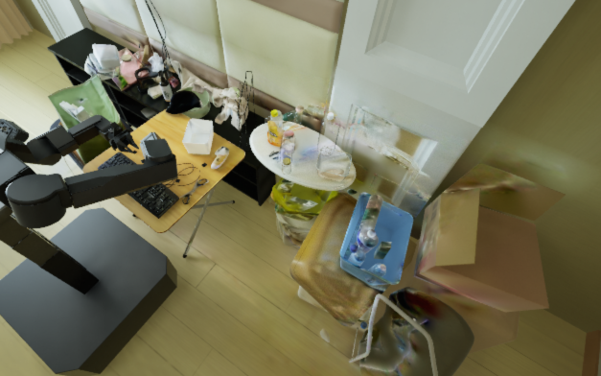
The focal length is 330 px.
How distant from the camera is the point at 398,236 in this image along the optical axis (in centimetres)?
158.0

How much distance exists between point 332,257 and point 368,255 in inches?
7.11

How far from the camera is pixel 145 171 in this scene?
1.057m

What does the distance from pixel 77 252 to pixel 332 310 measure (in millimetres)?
1262

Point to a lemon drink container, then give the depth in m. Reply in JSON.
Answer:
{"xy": [275, 128], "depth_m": 1.459}

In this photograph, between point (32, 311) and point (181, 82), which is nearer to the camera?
point (32, 311)

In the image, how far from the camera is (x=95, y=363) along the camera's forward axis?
1415mm

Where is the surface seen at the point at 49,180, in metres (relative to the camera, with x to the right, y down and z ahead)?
(-0.714, -0.020, 0.910)

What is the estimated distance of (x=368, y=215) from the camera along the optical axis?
4.732 feet

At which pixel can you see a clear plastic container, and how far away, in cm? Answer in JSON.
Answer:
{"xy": [332, 161], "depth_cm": 146.8}

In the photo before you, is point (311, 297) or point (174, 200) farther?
point (311, 297)

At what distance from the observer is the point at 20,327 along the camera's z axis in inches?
54.80

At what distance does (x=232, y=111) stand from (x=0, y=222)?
1.146 m

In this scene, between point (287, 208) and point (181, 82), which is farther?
point (181, 82)

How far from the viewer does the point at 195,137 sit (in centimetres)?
170.1

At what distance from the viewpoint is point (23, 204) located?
0.843m

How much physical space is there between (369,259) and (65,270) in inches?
51.70

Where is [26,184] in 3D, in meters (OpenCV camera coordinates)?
(-0.756, -0.009, 0.880)

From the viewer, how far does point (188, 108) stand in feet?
5.881
